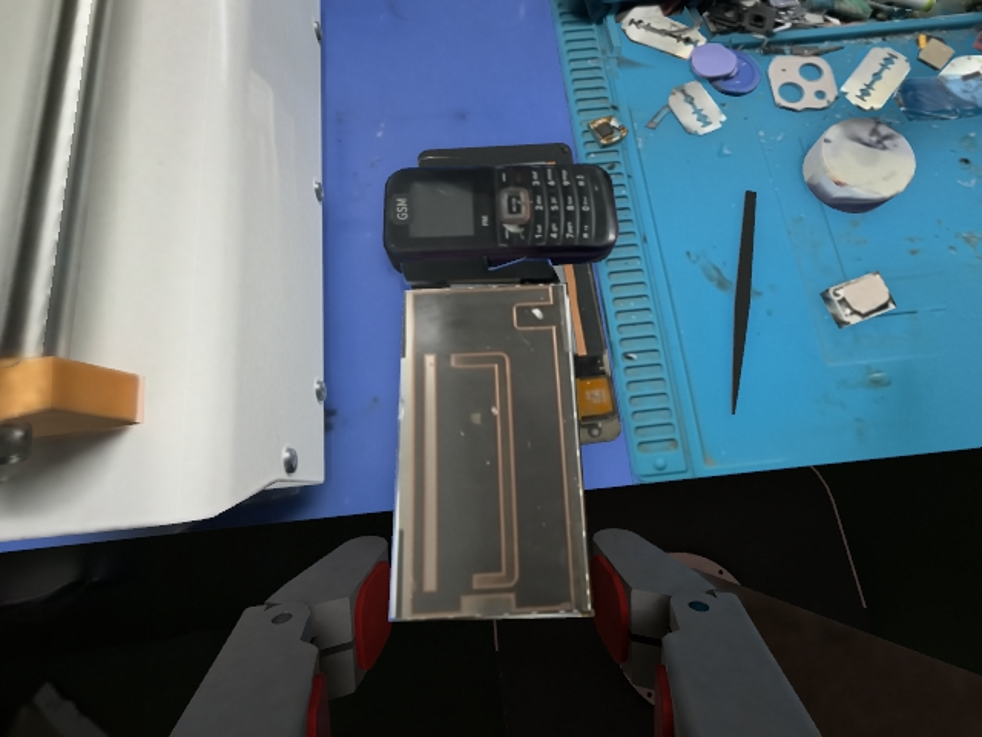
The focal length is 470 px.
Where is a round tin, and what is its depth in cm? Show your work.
Position in the image: (856, 165)
Opposite edges: (824, 132), (891, 198)
Span in pixels = √((891 - 824)² + (198 - 132)²) = 94 px
Actual span ≈ 4.6 cm
Depth = focal length · actual span / span in pixels = 470 · 4.6 / 94 = 23.0 cm
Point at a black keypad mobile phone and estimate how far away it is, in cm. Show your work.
Position in the image: (531, 226)
Opposite edges: (383, 221), (616, 210)
Span in pixels = √((616 - 383)² + (221 - 210)²) = 233 px
Actual span ≈ 11.0 cm
Depth = focal length · actual span / span in pixels = 470 · 11.0 / 233 = 22.2 cm
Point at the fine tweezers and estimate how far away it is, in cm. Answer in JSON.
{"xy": [743, 312], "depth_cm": 22.6}
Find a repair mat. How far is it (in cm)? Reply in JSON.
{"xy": [930, 366], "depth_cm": 22.2}
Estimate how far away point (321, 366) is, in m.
0.207
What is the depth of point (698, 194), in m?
0.246
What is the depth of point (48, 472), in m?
0.108
